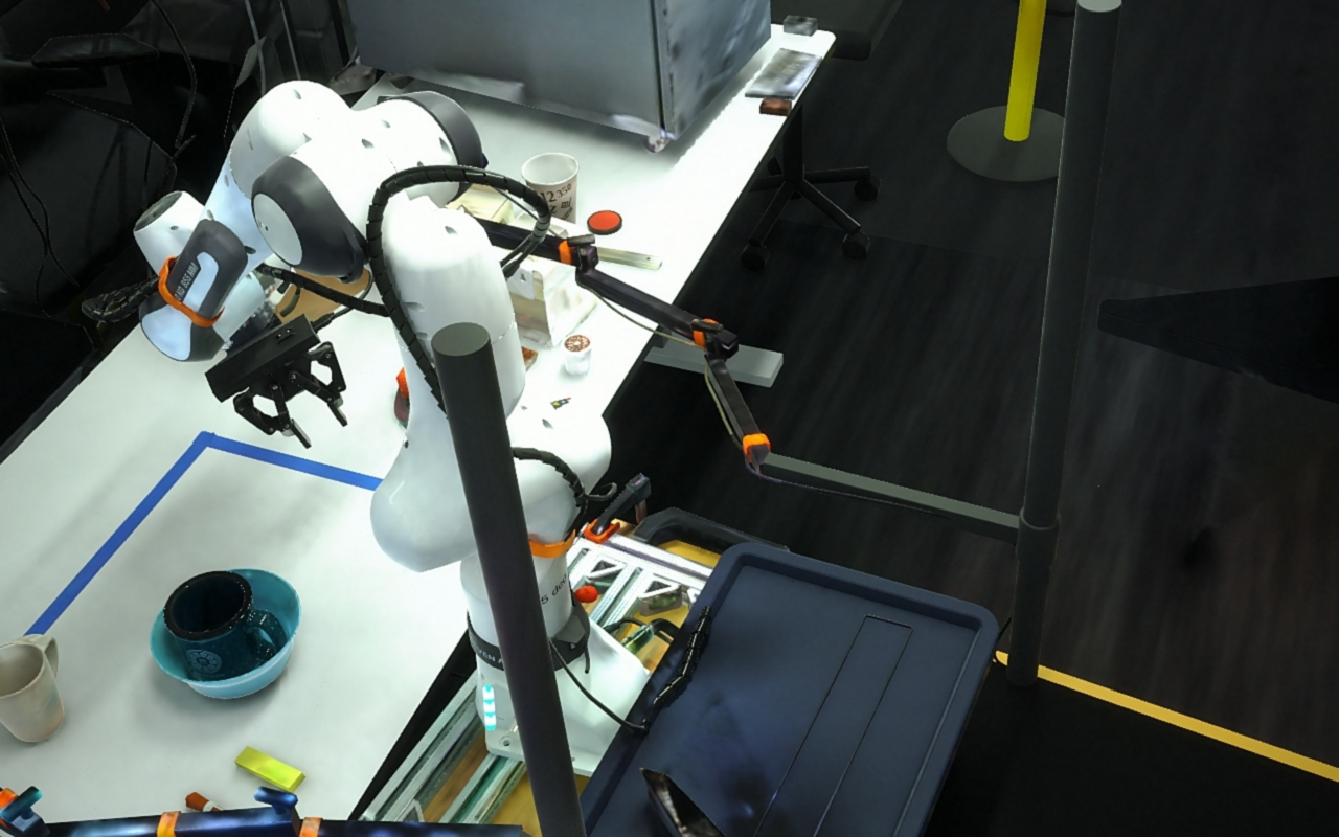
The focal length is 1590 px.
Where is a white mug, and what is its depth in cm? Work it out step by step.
Position in the image: (27, 671)
Opposite edges: (31, 634), (31, 741)
Size in the image = 741 − 634 = 107 px
Physical size ≈ 12.3 cm
Distance = focal length × physical size / size in the image = 1590 × 12.3 / 107 = 182.8 cm
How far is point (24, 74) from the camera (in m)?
3.261
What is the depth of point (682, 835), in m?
1.423
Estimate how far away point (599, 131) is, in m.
2.732
